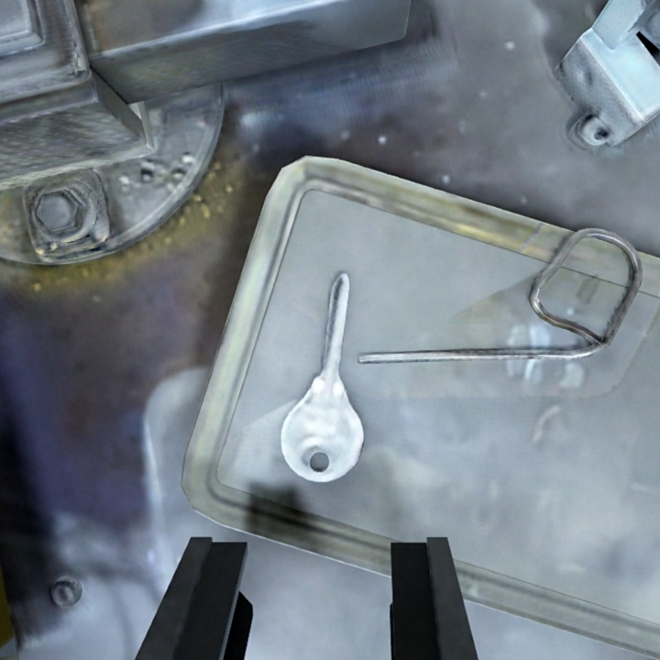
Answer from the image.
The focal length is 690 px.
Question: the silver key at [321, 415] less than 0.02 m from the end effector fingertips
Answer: no

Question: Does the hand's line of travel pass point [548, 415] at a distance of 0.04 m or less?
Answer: no

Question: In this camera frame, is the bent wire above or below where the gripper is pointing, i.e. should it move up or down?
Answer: up

